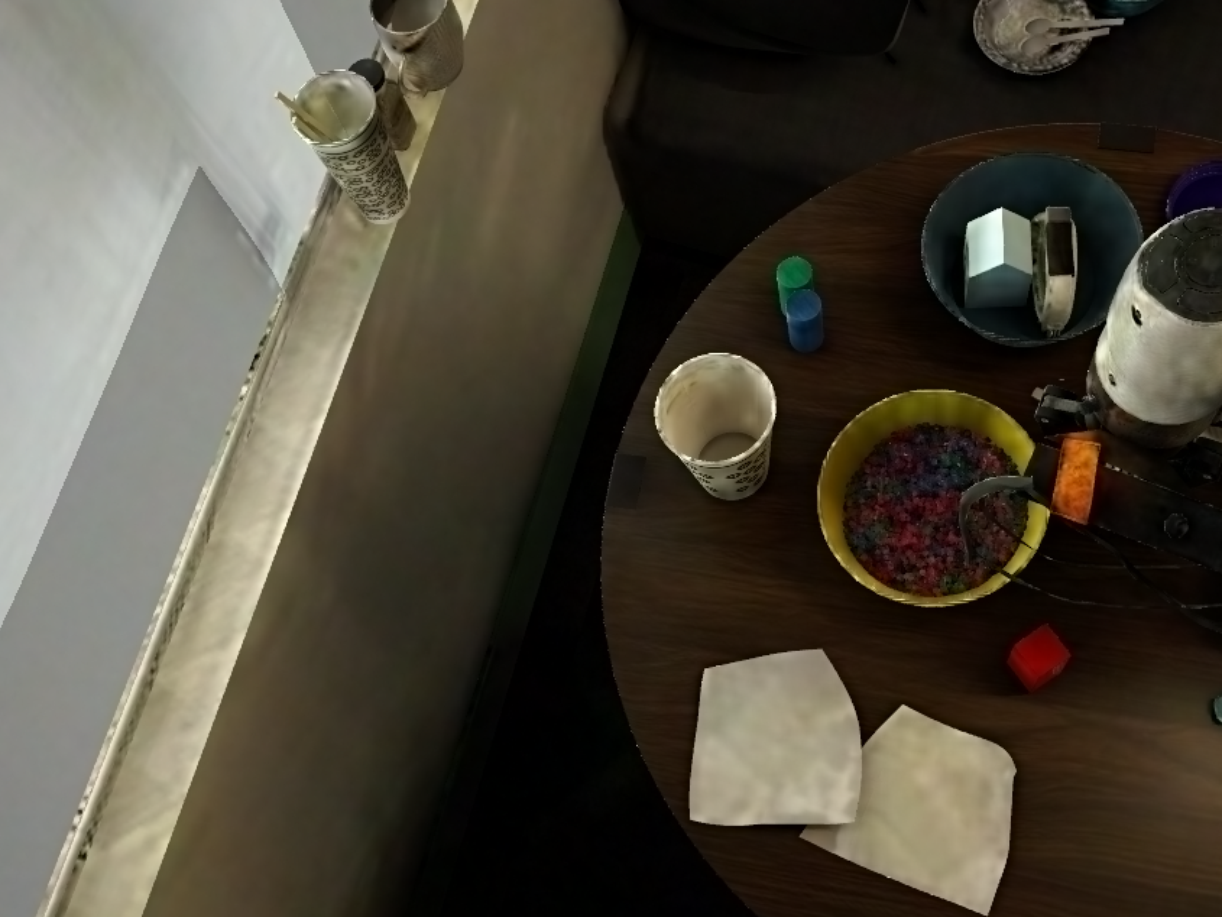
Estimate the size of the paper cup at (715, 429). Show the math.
Actual size ~ 8.8 cm
Endpoints: (682, 459), (769, 381)
Size in pixels = sqrt((769 - 682)**2 + (459 - 381)**2) = 117 px
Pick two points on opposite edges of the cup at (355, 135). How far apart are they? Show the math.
Actual size ~ 17.2 cm
Endpoints: (310, 79), (410, 203)
Size in pixels = sqrt((410 - 310)**2 + (203 - 79)**2) = 159 px
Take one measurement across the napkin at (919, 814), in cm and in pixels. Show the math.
Actual size ~ 12.2 cm
Endpoints: (892, 879), (955, 729)
Size in pixels = sqrt((955 - 892)**2 + (879 - 729)**2) = 163 px
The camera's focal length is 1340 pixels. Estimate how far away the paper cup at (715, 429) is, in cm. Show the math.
Distance from the camera = focal length * actual size / size in pixels = 1340 * 8.8 / 117 = 100.8 cm
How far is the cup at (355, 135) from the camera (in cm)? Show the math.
Distance from the camera = focal length * actual size / size in pixels = 1340 * 17.2 / 159 = 145.0 cm
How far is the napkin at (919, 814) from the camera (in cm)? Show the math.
Distance from the camera = focal length * actual size / size in pixels = 1340 * 12.2 / 163 = 100.3 cm
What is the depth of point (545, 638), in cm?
220.3
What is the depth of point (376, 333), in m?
1.476
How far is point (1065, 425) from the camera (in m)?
0.980
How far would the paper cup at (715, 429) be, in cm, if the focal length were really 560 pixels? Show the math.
Distance from the camera = focal length * actual size / size in pixels = 560 * 8.8 / 117 = 42.1 cm
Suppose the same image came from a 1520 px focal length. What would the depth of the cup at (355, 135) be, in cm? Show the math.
Distance from the camera = focal length * actual size / size in pixels = 1520 * 17.2 / 159 = 164.4 cm
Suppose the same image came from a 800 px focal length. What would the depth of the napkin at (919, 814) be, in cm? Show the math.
Distance from the camera = focal length * actual size / size in pixels = 800 * 12.2 / 163 = 59.9 cm
